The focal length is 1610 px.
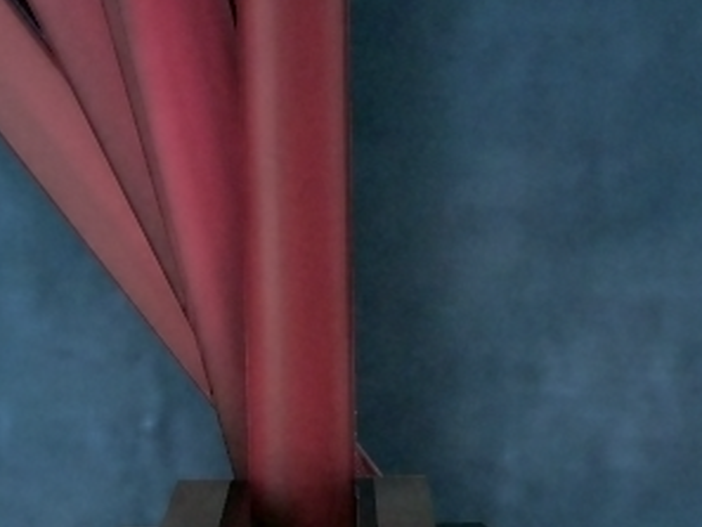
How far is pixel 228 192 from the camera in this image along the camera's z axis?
150mm

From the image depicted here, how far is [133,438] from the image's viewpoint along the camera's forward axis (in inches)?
7.51

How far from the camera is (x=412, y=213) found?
179 millimetres

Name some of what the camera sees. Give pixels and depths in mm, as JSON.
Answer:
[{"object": "paper fan", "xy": [223, 62], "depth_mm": 147}]

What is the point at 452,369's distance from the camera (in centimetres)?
18.4

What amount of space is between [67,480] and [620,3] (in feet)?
0.28

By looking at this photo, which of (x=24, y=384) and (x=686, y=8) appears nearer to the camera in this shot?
(x=686, y=8)

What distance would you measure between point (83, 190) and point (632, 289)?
61 mm

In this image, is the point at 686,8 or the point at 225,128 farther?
the point at 686,8

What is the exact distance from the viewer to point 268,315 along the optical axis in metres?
0.15

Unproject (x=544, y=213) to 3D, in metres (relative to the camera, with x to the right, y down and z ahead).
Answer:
(0.021, -0.005, 0.178)

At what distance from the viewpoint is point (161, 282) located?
17.6cm

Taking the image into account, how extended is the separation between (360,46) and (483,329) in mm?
35

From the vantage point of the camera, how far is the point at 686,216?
6.93 inches

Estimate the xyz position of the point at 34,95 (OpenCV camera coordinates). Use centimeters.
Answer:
(-3.3, -1.7, 17.2)

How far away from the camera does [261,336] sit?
150mm
